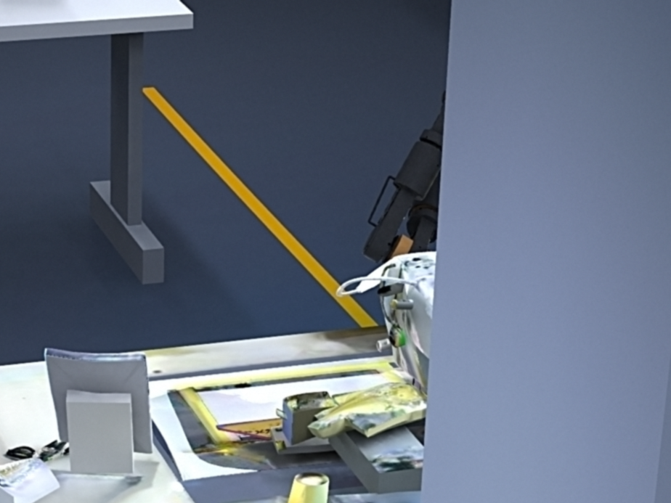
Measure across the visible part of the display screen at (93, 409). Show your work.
Real size ≈ 15.7 cm
Edge pixels: (55, 412), (151, 407)
Size in the image = √((151 − 55)² + (412 − 407)²) = 96 px
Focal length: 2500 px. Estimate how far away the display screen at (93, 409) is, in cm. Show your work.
Depth = focal length × real size ÷ size in the image = 2500 × 15.7 ÷ 96 = 408.9 cm
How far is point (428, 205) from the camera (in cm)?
445.1
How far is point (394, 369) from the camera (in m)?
4.41
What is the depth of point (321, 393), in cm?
400.2
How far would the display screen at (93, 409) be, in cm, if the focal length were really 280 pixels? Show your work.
Depth = focal length × real size ÷ size in the image = 280 × 15.7 ÷ 96 = 45.8 cm
